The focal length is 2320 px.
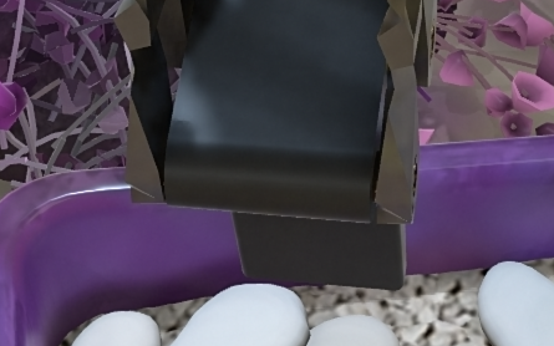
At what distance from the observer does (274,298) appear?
1.505ft

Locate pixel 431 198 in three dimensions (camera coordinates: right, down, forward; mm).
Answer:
(31, 5, 459)

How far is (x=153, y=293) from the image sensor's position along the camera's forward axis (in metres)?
0.474

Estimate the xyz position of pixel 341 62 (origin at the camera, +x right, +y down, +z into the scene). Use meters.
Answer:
(0.008, -0.013, 0.270)

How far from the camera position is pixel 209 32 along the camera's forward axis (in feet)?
0.896

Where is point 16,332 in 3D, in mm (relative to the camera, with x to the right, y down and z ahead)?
(-49, 30, 433)

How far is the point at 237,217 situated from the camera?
0.316 metres

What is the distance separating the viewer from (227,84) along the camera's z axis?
0.882 ft

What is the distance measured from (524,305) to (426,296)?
1.01 inches

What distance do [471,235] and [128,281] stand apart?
70mm

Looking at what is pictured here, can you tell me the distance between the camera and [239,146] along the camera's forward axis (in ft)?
0.866

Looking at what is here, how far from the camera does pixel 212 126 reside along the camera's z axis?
0.872 feet

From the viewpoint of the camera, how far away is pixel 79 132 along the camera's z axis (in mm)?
503

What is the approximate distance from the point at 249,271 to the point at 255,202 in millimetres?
67

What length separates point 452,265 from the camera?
1.561 ft
